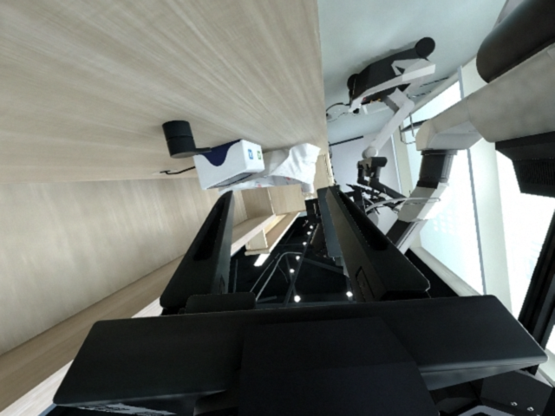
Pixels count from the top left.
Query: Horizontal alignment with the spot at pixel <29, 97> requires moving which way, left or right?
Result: Left, no doubt.
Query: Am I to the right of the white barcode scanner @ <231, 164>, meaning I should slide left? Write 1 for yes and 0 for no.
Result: 1
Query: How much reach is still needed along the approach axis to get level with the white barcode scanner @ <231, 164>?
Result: 233 millimeters in the pointing direction.
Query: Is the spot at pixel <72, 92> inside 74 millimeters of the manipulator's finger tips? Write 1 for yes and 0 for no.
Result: 0
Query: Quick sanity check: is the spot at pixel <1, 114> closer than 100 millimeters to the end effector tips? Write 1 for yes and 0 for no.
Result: 0
